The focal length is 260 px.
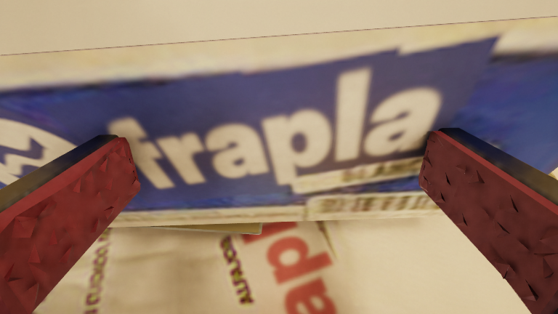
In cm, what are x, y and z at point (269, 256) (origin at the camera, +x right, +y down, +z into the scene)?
(-0.5, 5.1, 13.7)

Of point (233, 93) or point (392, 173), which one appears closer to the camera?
point (233, 93)

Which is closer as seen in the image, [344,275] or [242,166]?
[242,166]

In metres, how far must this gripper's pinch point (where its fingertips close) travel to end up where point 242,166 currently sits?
0.01

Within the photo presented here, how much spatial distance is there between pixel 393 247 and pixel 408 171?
75mm

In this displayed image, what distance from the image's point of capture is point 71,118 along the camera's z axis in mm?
66

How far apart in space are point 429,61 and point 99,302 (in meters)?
0.16

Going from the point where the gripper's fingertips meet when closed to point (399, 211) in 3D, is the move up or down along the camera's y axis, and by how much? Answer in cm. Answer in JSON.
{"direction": "down", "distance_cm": 2.1}

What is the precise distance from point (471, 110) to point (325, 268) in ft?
0.33

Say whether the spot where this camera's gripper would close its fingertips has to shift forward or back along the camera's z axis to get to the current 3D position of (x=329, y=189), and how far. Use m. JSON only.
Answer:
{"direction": "forward", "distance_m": 0.019}

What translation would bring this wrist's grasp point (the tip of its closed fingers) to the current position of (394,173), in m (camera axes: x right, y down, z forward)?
(0.038, 0.004, 0.011)

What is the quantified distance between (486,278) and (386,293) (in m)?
0.05

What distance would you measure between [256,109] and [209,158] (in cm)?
2.5

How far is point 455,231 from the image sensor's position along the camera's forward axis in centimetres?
14.8

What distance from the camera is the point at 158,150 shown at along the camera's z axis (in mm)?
76

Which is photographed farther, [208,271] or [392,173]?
[208,271]

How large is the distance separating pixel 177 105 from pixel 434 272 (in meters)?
0.14

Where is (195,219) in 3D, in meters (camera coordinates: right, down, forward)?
(-0.035, 0.027, 0.112)

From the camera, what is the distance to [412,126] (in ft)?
0.22

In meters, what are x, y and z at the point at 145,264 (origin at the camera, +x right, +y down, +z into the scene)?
(-0.067, 0.054, 0.133)

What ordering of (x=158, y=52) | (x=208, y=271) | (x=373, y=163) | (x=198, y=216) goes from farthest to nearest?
(x=208, y=271)
(x=198, y=216)
(x=373, y=163)
(x=158, y=52)

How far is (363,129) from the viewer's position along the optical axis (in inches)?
2.73

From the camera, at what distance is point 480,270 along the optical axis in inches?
5.36

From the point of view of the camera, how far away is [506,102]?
0.06m

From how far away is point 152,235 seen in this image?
142 millimetres

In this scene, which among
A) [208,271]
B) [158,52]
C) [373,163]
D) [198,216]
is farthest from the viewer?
[208,271]

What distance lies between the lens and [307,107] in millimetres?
63
